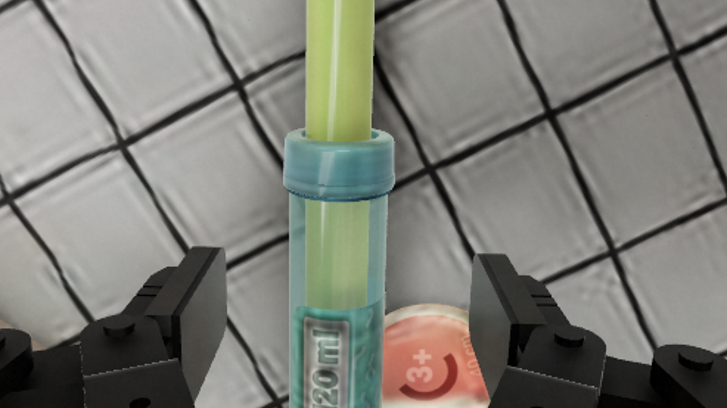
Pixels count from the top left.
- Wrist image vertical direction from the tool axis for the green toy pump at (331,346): Down
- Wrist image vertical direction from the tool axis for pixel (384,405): Down
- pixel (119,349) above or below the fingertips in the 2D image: Below
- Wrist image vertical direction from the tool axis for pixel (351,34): Up
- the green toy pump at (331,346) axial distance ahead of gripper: 0.6 inches
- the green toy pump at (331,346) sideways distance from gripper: 0.2 inches left
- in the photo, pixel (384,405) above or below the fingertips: Below
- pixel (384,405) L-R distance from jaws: 0.4 inches right
